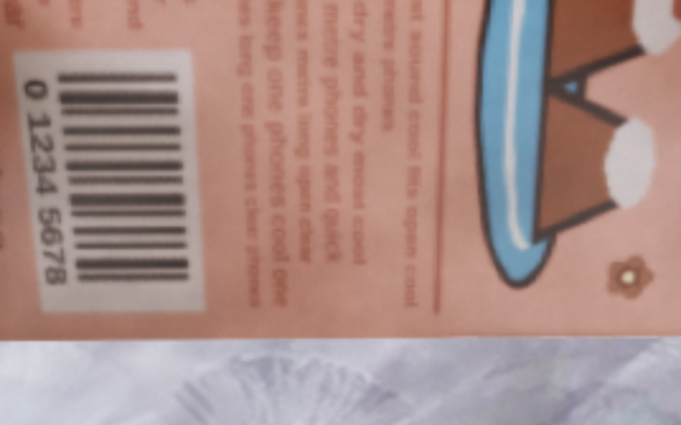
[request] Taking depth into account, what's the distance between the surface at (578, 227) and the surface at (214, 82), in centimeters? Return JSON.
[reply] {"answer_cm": 2.9}
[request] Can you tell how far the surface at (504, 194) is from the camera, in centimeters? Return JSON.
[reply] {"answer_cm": 9.9}
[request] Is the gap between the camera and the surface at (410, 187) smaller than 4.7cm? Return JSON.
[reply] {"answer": false}
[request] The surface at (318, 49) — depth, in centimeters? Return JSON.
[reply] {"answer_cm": 9.5}
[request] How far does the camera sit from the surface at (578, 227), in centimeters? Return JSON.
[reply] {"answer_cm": 10.1}
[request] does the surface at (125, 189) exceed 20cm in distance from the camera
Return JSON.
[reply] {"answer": false}
